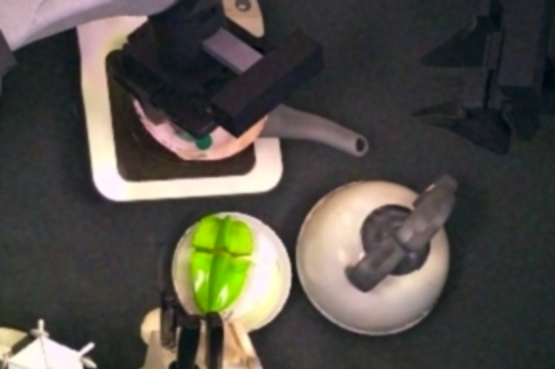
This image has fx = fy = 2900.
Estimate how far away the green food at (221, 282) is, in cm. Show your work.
Real size ≈ 4.0 cm
Edge pixels: (193, 281), (244, 284)
Size in the image = √((244 − 193)² + (284 − 281)²) = 51 px
Depth = focal length × real size / size in the image = 2900 × 4.0 / 51 = 227.5 cm
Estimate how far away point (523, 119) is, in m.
2.138
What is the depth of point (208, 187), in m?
2.299
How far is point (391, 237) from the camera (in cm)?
224.6
